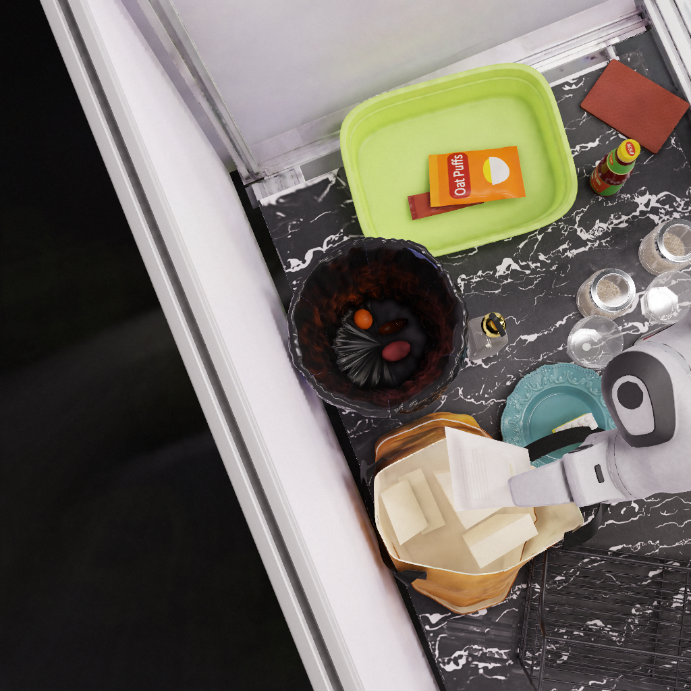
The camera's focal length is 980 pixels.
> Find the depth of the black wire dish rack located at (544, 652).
1.35 meters
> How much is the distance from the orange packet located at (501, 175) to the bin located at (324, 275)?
0.40 meters
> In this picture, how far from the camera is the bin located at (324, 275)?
1.42 meters
